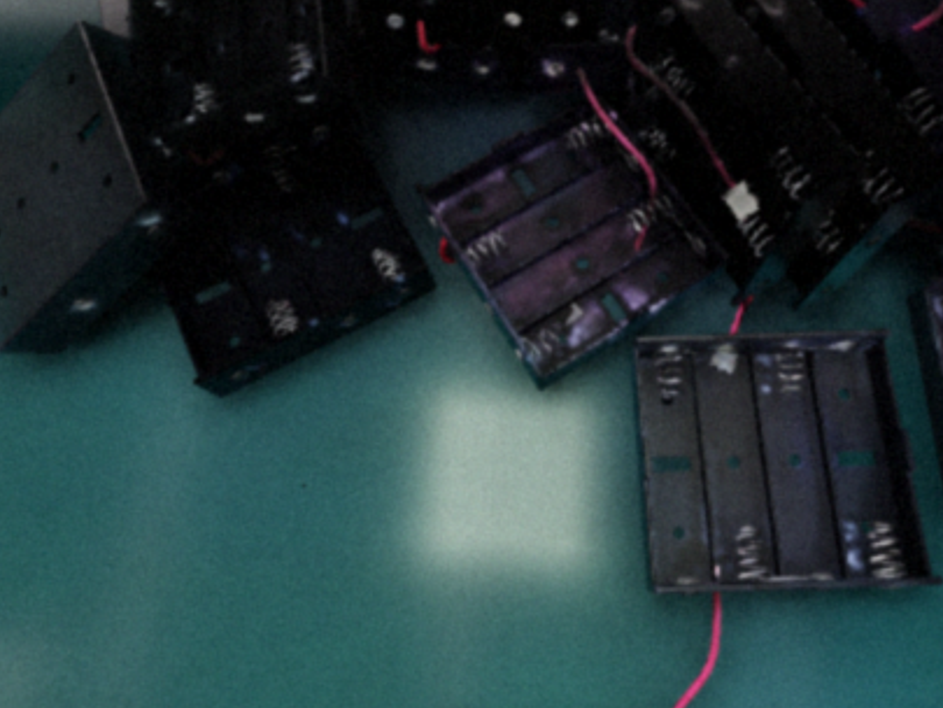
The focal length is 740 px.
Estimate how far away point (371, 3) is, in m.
0.185
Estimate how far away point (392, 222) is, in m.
0.210
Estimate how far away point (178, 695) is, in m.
0.168
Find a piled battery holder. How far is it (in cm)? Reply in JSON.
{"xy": [338, 292], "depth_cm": 20.2}
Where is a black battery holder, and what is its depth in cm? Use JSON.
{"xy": [36, 259], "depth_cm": 18.1}
